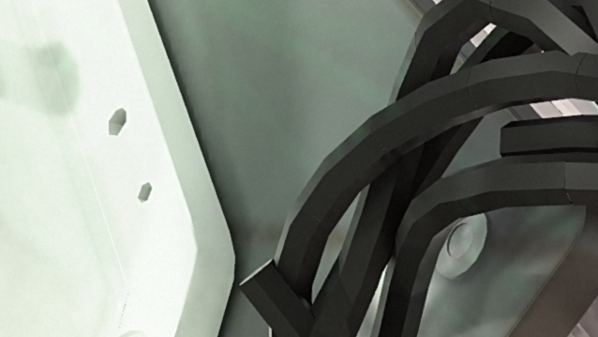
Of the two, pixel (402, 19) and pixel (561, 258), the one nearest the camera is pixel (561, 258).
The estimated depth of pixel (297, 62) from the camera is 44.8 cm.
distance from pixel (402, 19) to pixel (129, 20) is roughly 7.8 cm
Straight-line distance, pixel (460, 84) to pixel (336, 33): 10.2 cm.
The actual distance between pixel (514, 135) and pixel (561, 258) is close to 3.5 cm.
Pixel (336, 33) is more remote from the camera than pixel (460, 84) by 10.0 cm.
